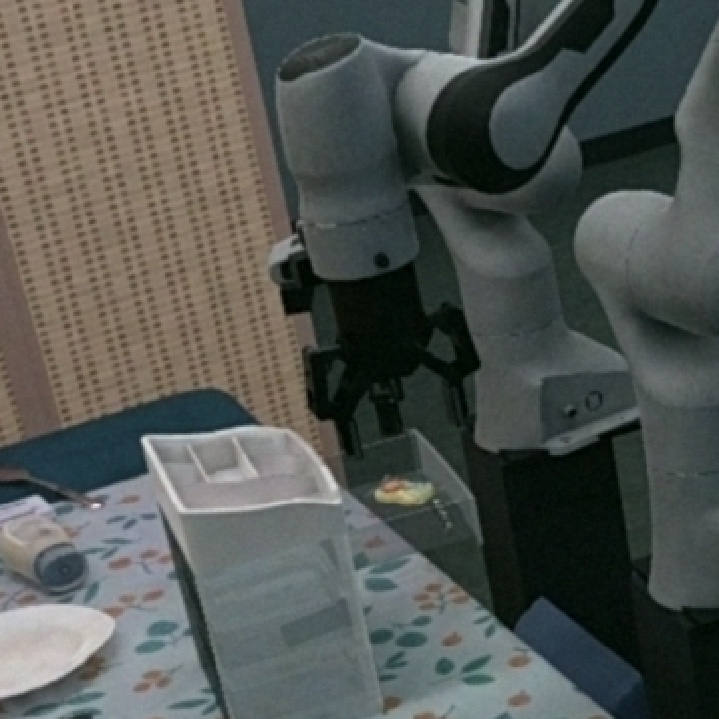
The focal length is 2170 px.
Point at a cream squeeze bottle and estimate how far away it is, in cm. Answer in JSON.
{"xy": [14, 547], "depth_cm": 239.1}
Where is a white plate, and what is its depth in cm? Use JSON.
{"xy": [58, 634], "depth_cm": 225.1}
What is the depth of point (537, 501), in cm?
254.1
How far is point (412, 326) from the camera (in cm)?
179.4
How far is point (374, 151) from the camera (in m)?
1.69
